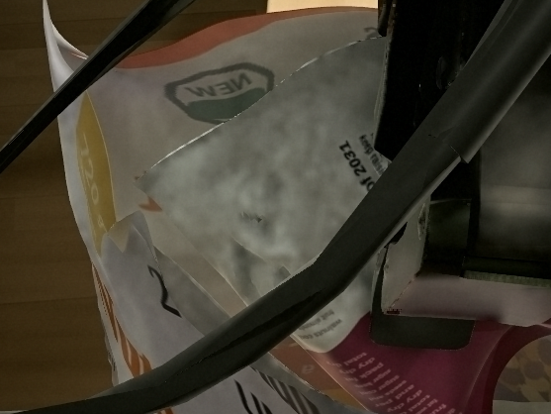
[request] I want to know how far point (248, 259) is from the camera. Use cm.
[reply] 28.2 cm
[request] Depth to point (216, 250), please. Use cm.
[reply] 28.6 cm
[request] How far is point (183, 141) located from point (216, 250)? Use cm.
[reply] 7.2 cm
